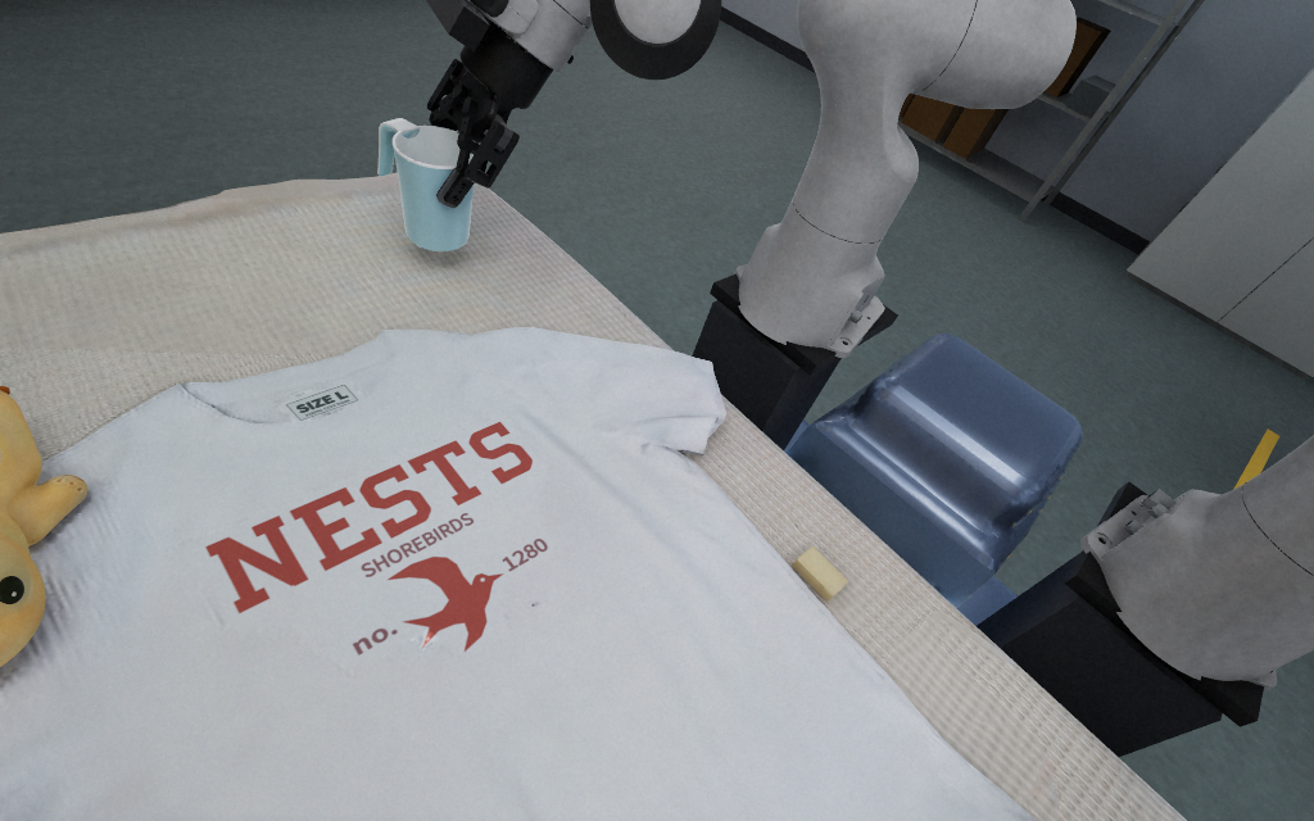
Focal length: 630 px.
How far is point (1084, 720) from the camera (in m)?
0.648
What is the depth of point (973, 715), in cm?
49.5
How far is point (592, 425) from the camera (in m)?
0.599
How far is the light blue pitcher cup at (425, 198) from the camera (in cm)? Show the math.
Actual size ≈ 12.2 cm
Opposite edges: (425, 125), (425, 248)
Size in pixels = 248 - 125 = 123 px
Distance from the camera = focal length × actual size / size in pixels = 630 × 12.2 / 123 = 62.5 cm
